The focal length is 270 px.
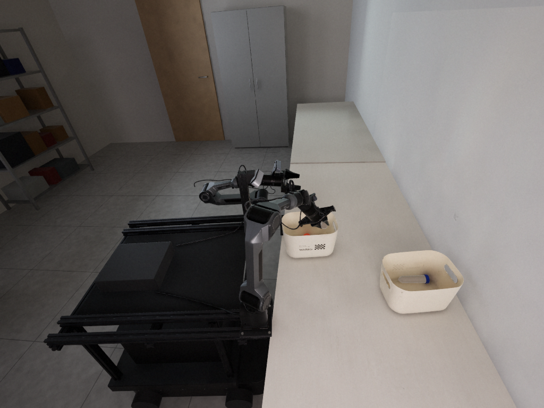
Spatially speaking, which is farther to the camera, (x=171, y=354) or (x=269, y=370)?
(x=171, y=354)

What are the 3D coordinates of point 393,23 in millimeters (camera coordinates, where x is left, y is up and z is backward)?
(-816, 1207, -1781)

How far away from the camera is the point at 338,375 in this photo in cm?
82.6

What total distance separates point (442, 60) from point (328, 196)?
0.849 meters

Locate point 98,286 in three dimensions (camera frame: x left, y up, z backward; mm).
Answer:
(741, -353, -1136)

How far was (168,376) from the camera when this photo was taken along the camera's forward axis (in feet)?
4.349

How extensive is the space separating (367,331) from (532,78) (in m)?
0.875

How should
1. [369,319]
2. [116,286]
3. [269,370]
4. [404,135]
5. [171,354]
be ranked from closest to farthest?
[269,370] < [369,319] < [116,286] < [171,354] < [404,135]

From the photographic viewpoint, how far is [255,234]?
767 millimetres

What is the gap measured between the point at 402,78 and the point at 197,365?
1983 millimetres

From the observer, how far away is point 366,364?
2.773ft

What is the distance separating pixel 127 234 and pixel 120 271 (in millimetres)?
365

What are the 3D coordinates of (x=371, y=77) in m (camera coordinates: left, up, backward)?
(-0.896, 1.140, -2.394)

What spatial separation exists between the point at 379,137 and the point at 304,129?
0.769m

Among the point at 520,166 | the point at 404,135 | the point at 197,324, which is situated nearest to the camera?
the point at 520,166

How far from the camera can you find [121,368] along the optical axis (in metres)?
1.371

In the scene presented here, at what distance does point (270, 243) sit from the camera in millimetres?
2422

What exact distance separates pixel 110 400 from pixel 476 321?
72.10 inches

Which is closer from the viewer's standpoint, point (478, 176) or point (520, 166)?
point (520, 166)

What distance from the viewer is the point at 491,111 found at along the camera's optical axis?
83.6 cm

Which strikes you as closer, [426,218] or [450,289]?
[450,289]

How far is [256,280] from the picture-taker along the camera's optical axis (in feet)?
2.730

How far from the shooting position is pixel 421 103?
1.352m
